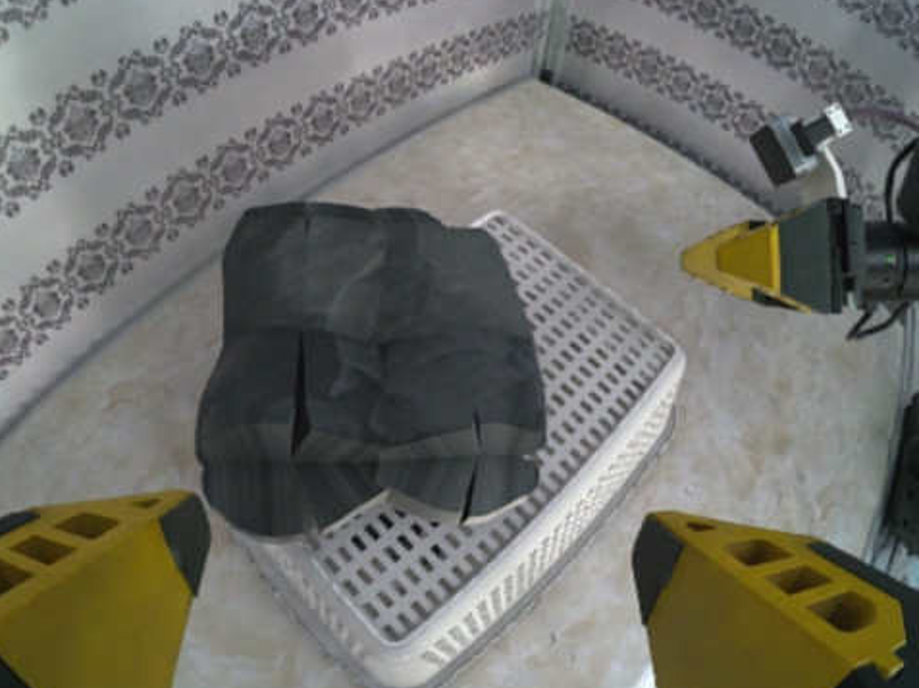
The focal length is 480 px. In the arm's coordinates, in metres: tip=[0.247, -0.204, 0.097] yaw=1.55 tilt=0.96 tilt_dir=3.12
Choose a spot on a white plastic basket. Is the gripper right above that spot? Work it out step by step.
White plastic basket: at (420, 656)
Spot straight below the gripper: (421, 577)
Offset right in the image: about 0.002 m
Offset up in the image: about -0.044 m
Image right, in the arm's axes = (cos(yaw), sin(yaw)) = (cos(1.55), sin(1.55)) = (0.021, 1.000)
Image up, in the arm's axes = (-sin(yaw), cos(yaw)) = (-1.000, 0.021)
Move = offset right * image right + offset up * image up = 0.002 * (0.021, 1.000) + (-0.044) * (-1.000, 0.021) = (0.044, 0.001) m
Target = tip + move = (0.247, -0.204) + (0.044, 0.001) = (0.291, -0.203) m
Distance to move = sqrt(0.044^2 + 0.001^2) = 0.044 m
Lined up (within 0.02 m)? 0.044 >= 0.02, so no
